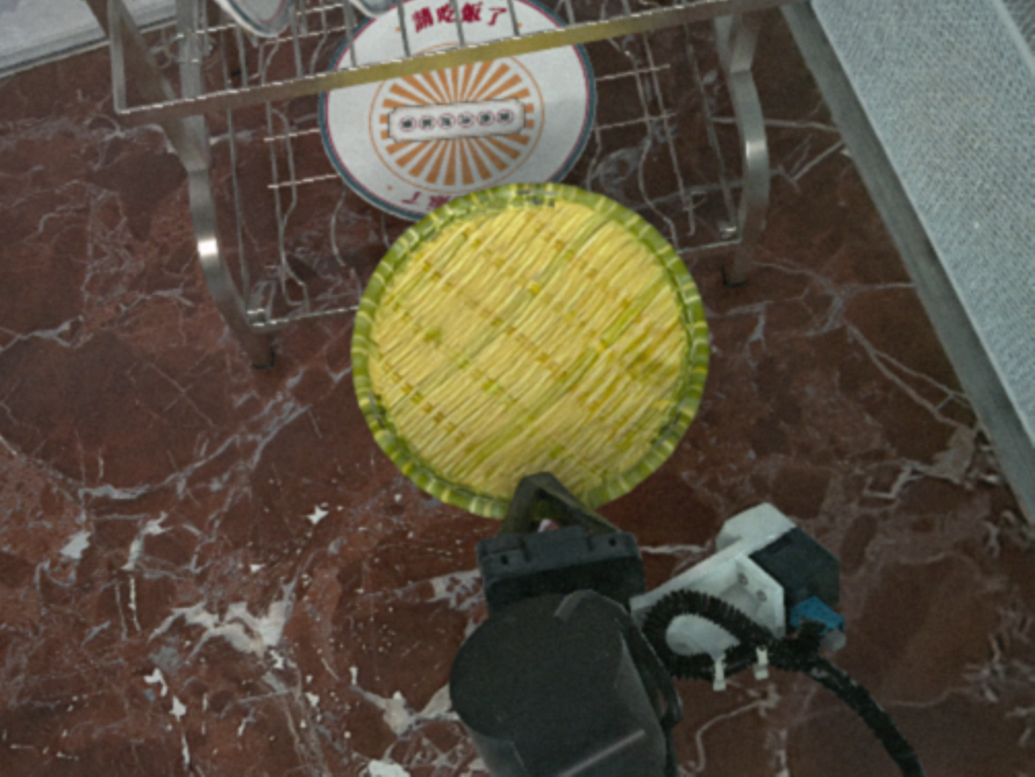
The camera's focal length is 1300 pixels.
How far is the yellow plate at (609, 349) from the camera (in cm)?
65.4
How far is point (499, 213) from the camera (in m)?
0.697
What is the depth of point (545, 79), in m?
0.838
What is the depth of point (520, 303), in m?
0.683
